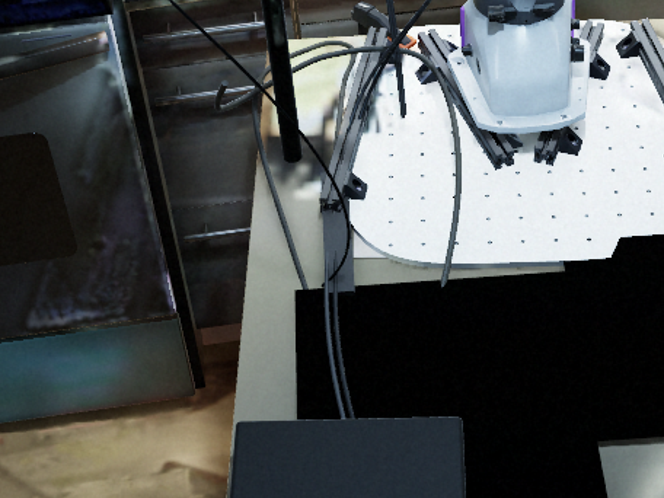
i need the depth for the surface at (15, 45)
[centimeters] 222
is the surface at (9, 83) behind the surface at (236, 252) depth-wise No
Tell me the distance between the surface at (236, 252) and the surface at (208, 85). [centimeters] 37
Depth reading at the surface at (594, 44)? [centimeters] 212
